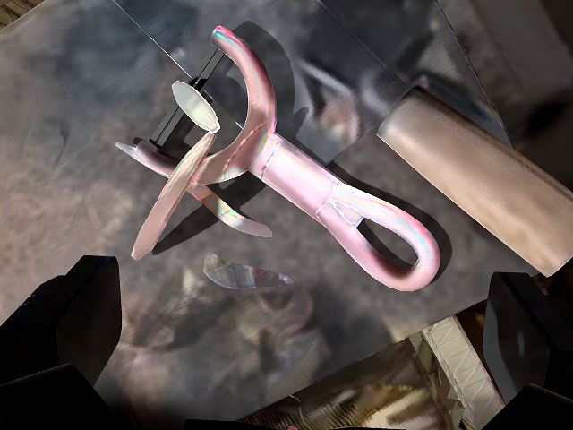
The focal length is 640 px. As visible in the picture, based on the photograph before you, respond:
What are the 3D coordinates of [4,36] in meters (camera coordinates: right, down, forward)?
(-0.136, -0.086, 0.307)

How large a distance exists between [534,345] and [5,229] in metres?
0.257

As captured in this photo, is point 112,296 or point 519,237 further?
point 519,237

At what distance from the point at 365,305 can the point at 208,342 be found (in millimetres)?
71

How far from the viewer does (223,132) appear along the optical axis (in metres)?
0.283

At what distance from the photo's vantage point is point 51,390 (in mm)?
84

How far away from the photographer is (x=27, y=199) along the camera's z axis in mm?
300

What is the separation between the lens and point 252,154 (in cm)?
27.1

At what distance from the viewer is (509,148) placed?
0.240 m

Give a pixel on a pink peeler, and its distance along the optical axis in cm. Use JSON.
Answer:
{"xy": [297, 178], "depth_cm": 27.0}

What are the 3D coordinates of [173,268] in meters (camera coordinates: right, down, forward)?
(-0.050, 0.024, 0.284)

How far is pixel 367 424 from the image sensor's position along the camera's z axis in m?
0.352

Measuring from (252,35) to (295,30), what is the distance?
20 millimetres

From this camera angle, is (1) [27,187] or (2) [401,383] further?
(2) [401,383]

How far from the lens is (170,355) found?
0.281m

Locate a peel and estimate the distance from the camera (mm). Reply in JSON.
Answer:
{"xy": [234, 278], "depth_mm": 276}

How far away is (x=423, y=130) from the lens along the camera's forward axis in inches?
9.65

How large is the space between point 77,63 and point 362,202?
149 millimetres

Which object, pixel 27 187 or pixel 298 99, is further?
pixel 27 187
